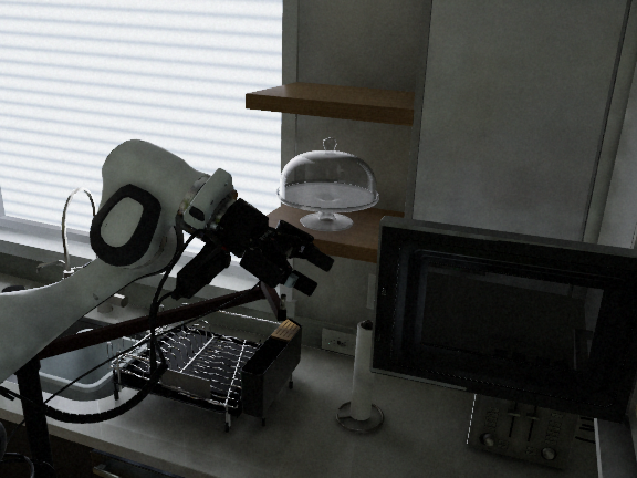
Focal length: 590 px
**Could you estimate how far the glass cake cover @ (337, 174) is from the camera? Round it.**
1.5 m

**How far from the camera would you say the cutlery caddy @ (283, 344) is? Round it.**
1.8 m

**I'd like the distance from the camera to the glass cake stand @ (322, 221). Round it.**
1.6 m

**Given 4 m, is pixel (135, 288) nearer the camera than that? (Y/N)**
Y

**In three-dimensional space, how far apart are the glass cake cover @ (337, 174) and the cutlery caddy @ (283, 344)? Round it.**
0.6 m

